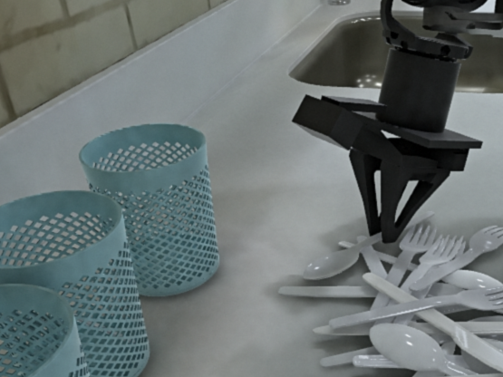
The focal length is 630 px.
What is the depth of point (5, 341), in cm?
34.0
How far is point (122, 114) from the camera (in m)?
0.68
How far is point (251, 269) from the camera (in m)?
0.53
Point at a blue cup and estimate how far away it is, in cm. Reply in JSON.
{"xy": [118, 369], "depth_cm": 40.3}
